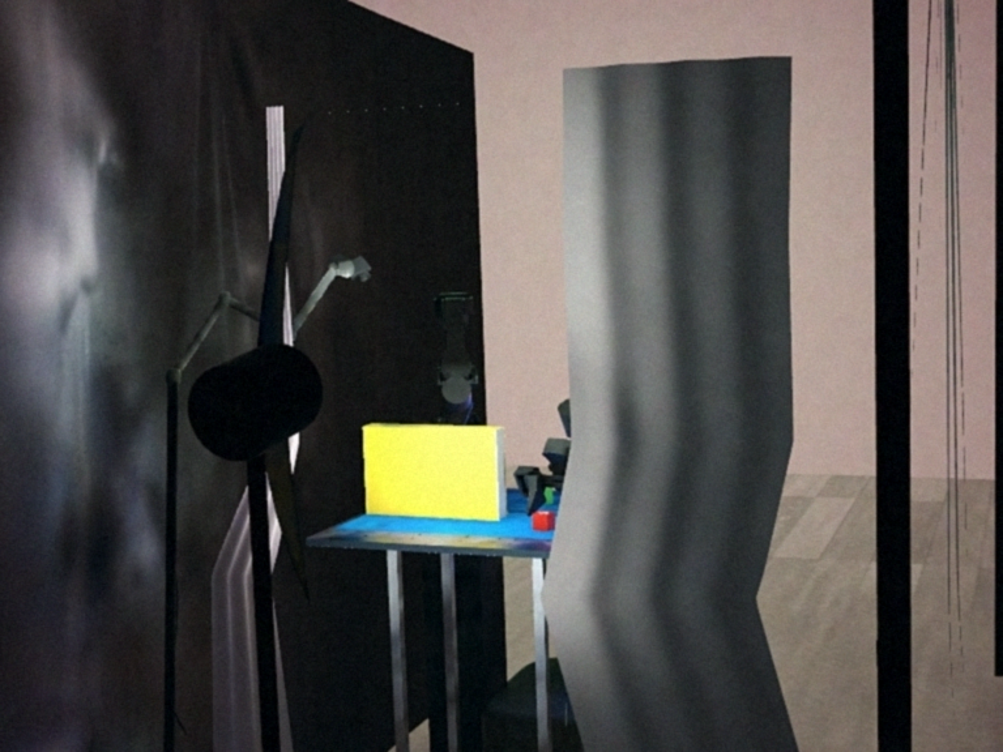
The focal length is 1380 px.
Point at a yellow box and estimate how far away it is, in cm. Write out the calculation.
Location: (440, 471)
Edges: (364, 470), (505, 473)
Apparent span = √((505 - 364)² + (473 - 470)²) = 141 px
Physical span ≈ 27.6 cm
Distance from the camera = focal length · physical span / apparent span = 1380 · 27.6 / 141 = 270.1 cm
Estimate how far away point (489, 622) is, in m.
3.10
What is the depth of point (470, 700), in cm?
308.8
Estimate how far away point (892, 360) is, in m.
0.89
